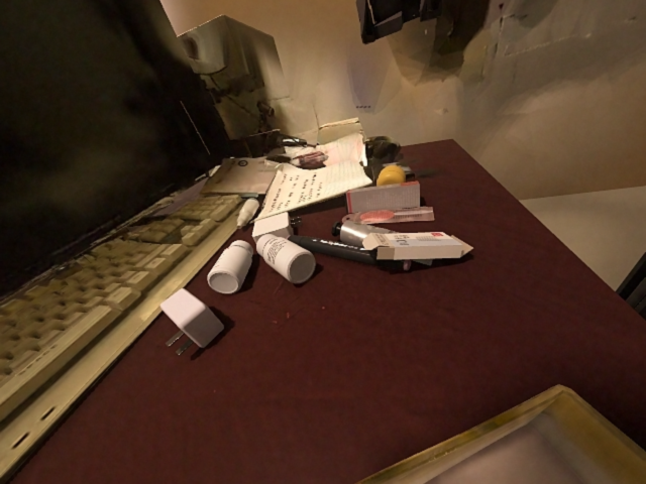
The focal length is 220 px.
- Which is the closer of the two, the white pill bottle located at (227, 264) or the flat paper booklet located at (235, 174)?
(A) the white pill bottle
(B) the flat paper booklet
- A
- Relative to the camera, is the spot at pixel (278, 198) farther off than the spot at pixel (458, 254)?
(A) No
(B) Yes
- B
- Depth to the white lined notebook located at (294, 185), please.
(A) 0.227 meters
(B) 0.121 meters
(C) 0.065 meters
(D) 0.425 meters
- D
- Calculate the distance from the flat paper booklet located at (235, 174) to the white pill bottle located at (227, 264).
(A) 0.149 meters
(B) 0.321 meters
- B
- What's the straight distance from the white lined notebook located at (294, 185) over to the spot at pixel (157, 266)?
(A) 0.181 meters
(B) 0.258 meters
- B
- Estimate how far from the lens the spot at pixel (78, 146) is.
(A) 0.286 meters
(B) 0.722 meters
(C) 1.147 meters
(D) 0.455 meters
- A
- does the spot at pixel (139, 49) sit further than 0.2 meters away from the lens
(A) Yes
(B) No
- A
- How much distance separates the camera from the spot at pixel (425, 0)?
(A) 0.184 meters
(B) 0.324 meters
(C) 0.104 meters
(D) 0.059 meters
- B
